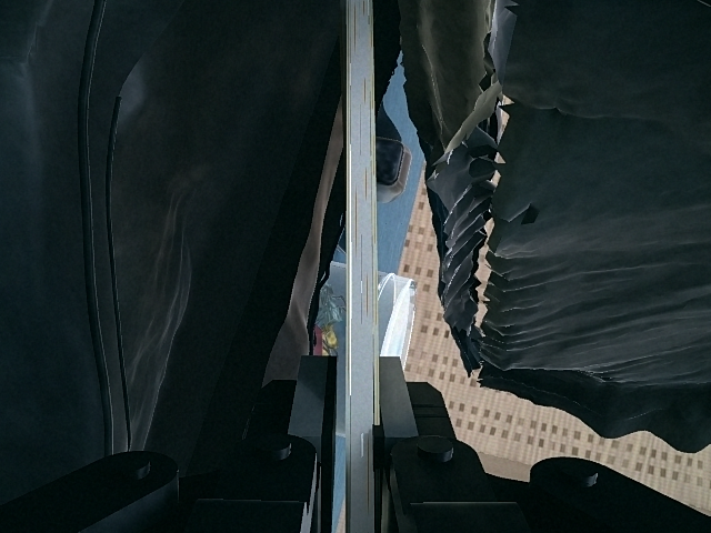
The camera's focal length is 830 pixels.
[request] The surface at <230, 445> — depth?
A) 36.9 cm
B) 80.1 cm
C) 54.3 cm
[reply] A
[request] The surface at <439, 154> — depth?
A) 31.7 cm
B) 52.7 cm
[reply] A
[request] The surface at <424, 133> — depth?
A) 10.5 cm
B) 32.4 cm
C) 6.0 cm
D) 18.5 cm
[reply] B
[request] The surface at <393, 232> — depth?
A) 81.1 cm
B) 140.5 cm
[reply] A
[request] The surface at <74, 121> — depth?
A) 7.7 cm
B) 14.9 cm
[reply] B
[request] The surface at <296, 21> — depth?
A) 9.4 cm
B) 37.0 cm
C) 18.7 cm
[reply] B
